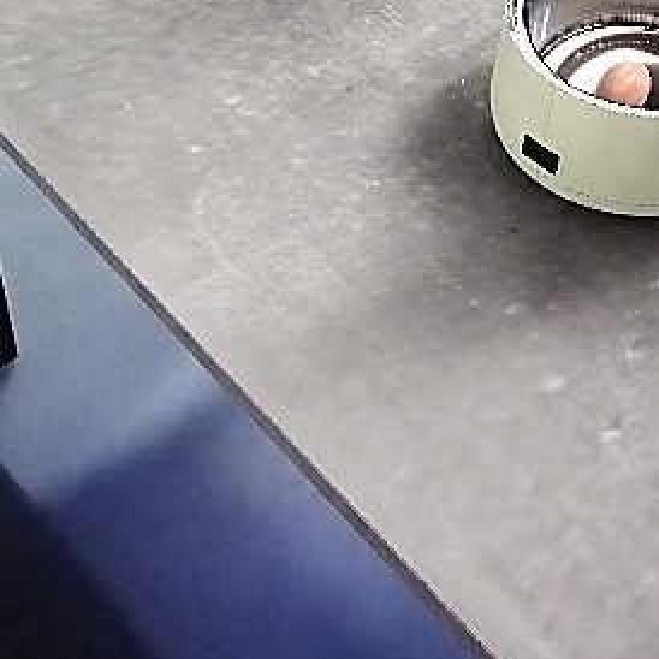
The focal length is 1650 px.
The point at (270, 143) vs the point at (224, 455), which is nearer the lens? the point at (270, 143)
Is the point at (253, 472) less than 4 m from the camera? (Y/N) Y
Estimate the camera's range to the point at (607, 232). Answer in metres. 1.43 m
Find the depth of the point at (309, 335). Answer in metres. 1.35 m
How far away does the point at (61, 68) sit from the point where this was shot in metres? 1.55 m
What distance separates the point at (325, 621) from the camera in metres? 2.03 m
